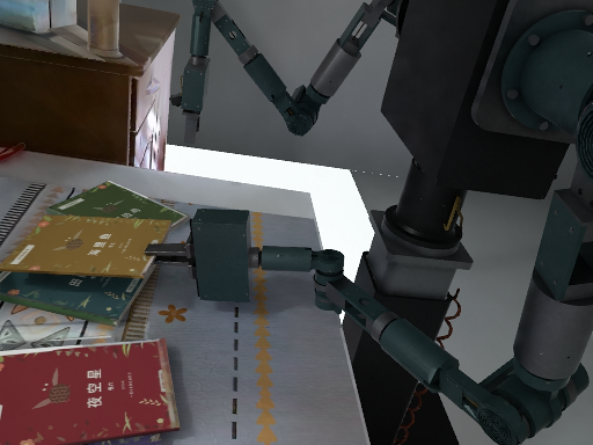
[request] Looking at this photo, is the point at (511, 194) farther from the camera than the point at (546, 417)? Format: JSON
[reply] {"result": true}
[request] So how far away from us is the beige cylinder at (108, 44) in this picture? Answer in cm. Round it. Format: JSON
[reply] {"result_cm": 127}
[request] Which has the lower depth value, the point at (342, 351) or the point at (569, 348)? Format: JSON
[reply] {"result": "point at (569, 348)"}
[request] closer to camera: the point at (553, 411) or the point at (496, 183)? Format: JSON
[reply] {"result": "point at (553, 411)"}
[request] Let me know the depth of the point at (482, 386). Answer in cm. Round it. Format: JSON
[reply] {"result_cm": 63}
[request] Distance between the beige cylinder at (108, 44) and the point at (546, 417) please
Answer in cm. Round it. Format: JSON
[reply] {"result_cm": 119}
